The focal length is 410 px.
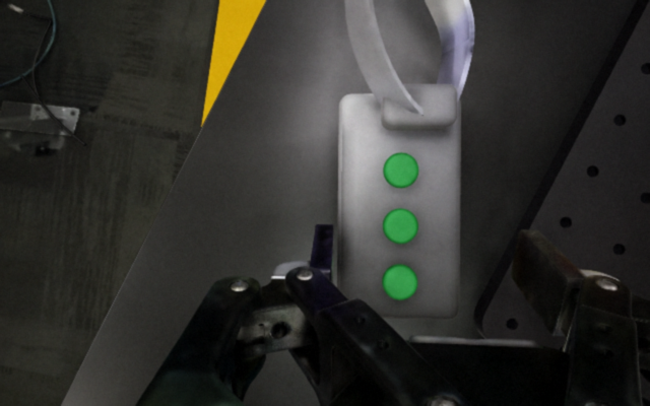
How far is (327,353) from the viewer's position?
98mm

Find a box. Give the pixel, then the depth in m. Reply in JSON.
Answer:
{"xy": [386, 158], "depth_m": 0.163}

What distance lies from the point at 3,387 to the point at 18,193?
0.457 metres

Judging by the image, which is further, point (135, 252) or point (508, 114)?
point (135, 252)

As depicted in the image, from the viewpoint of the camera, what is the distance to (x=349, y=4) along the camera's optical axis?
13.6 cm

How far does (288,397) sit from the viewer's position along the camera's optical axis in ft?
0.651

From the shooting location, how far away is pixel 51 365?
0.956m

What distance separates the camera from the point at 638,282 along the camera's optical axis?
17.8 cm

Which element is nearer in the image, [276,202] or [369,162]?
[369,162]

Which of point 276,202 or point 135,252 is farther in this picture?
point 135,252

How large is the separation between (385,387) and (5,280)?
3.860ft

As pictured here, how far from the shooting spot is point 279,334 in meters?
0.118

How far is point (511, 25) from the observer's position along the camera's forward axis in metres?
0.195

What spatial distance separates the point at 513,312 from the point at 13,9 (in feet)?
4.017

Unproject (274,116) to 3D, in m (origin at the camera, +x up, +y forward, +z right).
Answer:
(0.043, 0.201, -0.025)

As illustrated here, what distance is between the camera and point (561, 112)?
0.634 feet

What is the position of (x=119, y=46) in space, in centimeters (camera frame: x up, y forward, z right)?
(36.6, 95.3, -47.9)

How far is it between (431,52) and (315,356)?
15.1 centimetres
